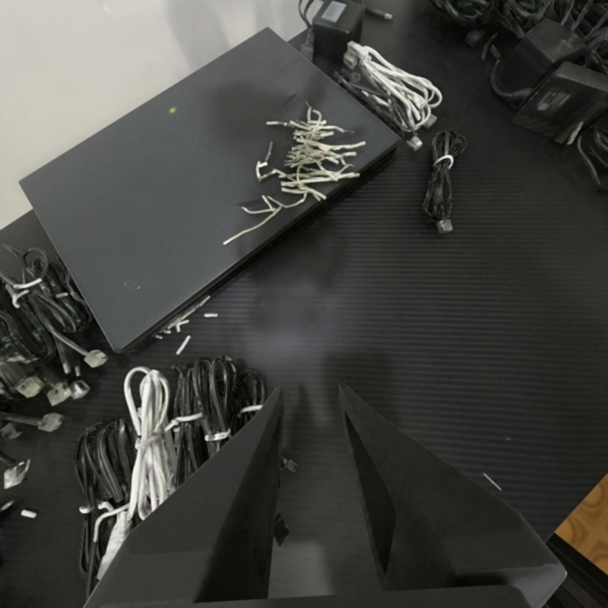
Q1. how far away is the white coiled cable at (358,50) from the camera in this shot
I need it in inches.
A1. 7.9 inches

Q2. Which one's further back, pixel (556,148) or the white tied cable at (153,464)?
A2. pixel (556,148)

Q3. How far back from the lens is pixel (362,260)? I need it in inches.
A3. 7.6 inches

Q4. distance from the white tied cable at (153,464) to the white coiled cable at (358,50)? I need it in inches.
A4. 17.3 inches

Q5. Quick one: depth of pixel (560,328)? I need it in inches.
A5. 6.8 inches

